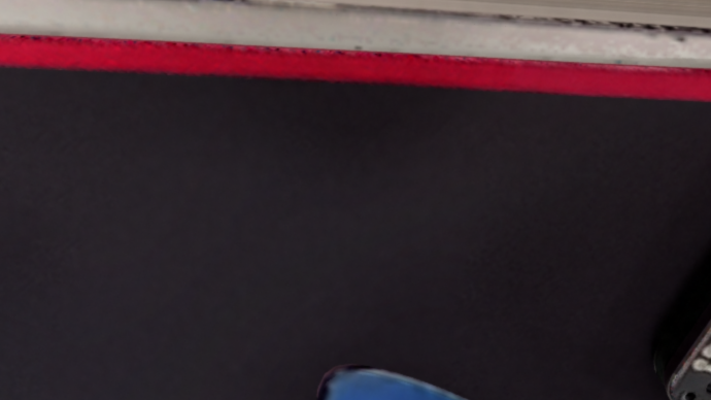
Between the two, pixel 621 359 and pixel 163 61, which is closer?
pixel 163 61

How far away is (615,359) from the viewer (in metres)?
0.17

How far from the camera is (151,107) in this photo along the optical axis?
5.88 inches

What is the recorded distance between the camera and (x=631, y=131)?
0.14 metres

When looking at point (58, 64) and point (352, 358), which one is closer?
point (58, 64)

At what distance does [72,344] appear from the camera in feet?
0.56

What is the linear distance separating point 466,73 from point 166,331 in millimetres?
73

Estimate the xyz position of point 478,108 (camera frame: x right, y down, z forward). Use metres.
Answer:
(0.020, -0.015, 0.145)

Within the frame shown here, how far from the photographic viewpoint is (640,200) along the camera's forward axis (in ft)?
0.49

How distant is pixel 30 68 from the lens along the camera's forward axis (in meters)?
0.15

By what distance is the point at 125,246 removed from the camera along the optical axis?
0.530 ft

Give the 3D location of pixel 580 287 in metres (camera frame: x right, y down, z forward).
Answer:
(0.040, 0.016, 0.159)

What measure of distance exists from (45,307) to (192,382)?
0.098 feet

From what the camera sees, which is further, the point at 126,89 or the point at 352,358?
the point at 352,358

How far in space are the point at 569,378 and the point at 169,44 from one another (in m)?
0.09

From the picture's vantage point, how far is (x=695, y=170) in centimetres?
14.8

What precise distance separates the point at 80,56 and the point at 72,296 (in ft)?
0.15

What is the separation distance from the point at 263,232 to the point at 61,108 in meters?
0.04

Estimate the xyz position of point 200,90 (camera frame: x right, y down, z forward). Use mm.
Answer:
(-25, -18, 147)

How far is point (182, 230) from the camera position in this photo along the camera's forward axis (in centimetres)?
15.9
